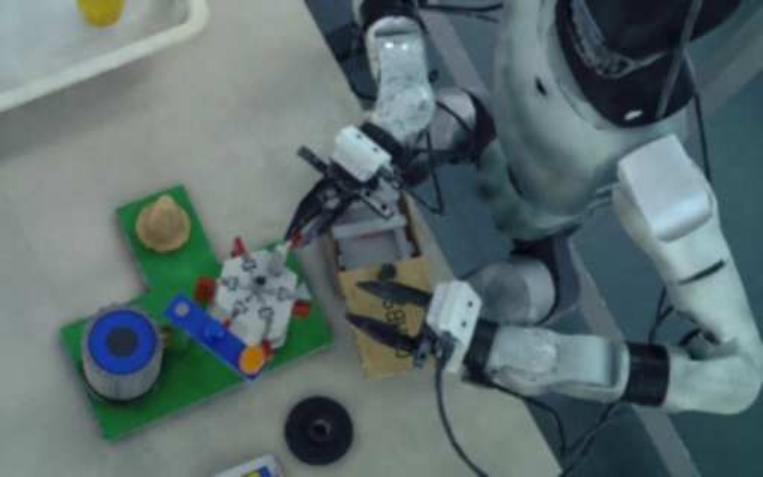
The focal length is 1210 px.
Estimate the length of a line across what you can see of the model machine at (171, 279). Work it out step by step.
Physical size ≈ 22.4 cm
Edge pixels: (138, 199), (220, 393)
Size in the image = √((220 - 138)² + (393 - 199)²) = 211 px
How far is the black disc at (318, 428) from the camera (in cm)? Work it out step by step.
Physical size ≈ 7.2 cm
Edge pixels: (318, 396), (318, 466)
Size in the image = 466 - 396 = 70 px
Distance = focal length × physical size / size in the image = 1210 × 7.2 / 70 = 124.5 cm
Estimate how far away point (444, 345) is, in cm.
107.2
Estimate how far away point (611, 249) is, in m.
2.26
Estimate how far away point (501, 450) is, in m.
1.29
